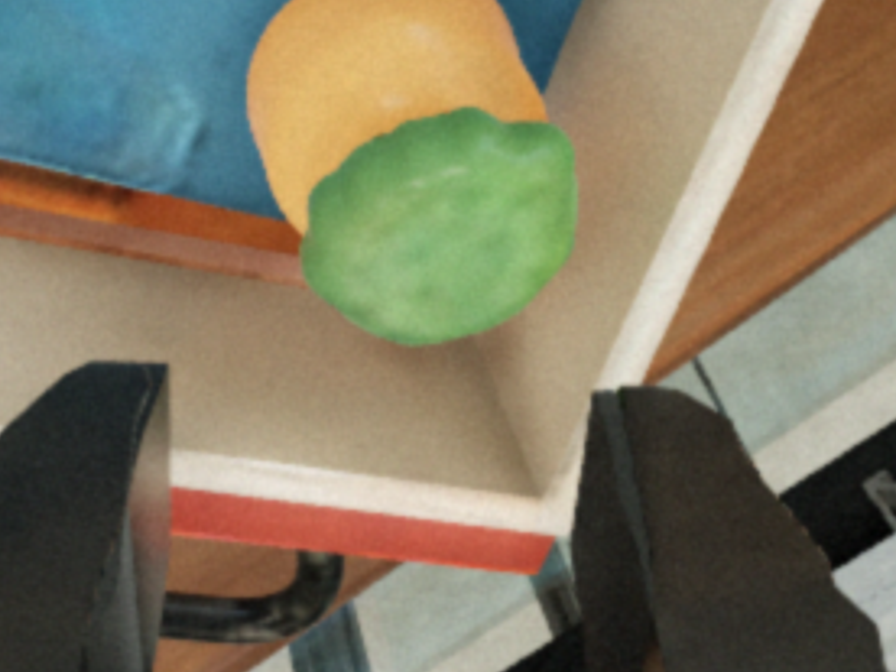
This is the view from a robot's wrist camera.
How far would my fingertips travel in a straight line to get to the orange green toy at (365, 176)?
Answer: 3.7 cm
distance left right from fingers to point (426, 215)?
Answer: Right by 0.7 cm
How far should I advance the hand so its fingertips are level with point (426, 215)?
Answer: 3.2 cm
